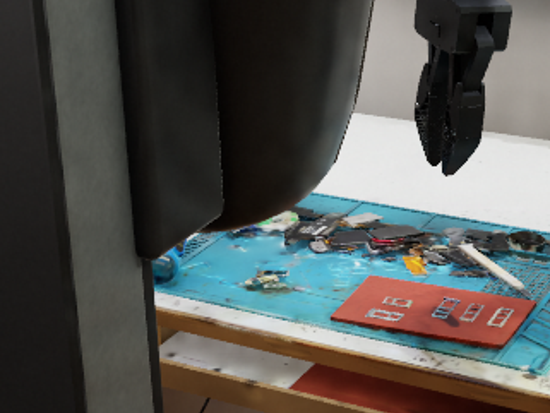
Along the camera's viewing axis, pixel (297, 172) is 1.0 meters out.
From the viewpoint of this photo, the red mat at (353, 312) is 1.5 meters away.
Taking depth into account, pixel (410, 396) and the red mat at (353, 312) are 0.1 meters apart.
